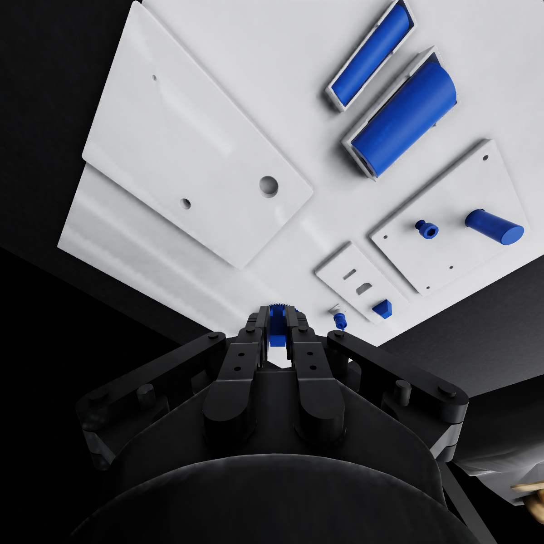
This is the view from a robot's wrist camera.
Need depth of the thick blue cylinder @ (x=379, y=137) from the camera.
~5.8 inches
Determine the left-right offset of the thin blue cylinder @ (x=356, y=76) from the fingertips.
right 2.1 inches
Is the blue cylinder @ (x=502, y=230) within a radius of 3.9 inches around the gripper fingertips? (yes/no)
no
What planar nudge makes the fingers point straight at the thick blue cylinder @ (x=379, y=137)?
right 2.7 inches, then up 4.8 inches
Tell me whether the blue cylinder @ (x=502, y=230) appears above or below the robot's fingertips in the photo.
above
